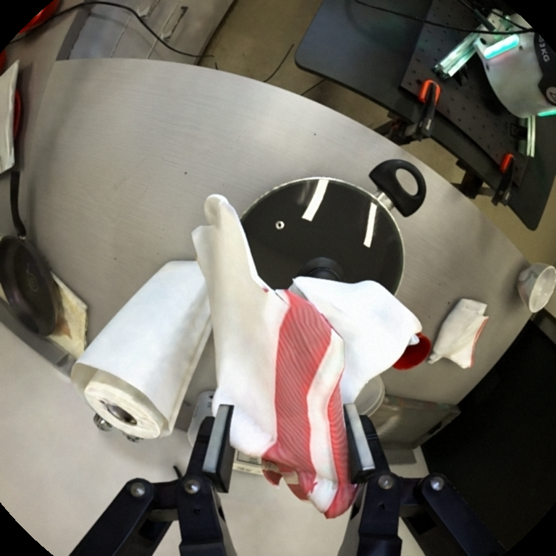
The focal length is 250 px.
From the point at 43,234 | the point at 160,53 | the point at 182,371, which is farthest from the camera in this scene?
the point at 160,53

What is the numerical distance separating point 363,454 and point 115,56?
967 mm

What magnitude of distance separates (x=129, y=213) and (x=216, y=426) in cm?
44.3

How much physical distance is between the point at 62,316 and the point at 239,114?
0.679 m

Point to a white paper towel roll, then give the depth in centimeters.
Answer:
[153, 370], 21.6 centimeters

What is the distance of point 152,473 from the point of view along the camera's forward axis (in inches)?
16.01

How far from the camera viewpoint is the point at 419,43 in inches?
8.20

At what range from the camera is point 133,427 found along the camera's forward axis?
0.748 feet

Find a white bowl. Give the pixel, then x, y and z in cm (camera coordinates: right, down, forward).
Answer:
(532, 279), at (60.5, 0.4, 36.1)

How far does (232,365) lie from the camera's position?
0.351 feet

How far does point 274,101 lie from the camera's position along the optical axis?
1.035ft

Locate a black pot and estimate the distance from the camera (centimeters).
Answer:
(388,177), 26.4 centimeters

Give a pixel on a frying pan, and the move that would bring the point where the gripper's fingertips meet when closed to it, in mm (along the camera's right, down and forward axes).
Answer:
(32, 274), offset (-705, -73, 351)

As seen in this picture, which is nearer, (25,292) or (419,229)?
(419,229)

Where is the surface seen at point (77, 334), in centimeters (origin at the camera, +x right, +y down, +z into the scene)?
(-56.8, 16.1, 52.1)

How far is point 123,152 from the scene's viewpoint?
0.345 metres

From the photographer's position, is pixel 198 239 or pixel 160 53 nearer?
pixel 198 239

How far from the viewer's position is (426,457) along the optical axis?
0.686m

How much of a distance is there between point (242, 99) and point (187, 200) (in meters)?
0.192

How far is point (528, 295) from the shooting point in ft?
1.222

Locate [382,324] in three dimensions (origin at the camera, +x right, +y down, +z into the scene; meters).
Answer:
(0.045, 0.020, 0.098)
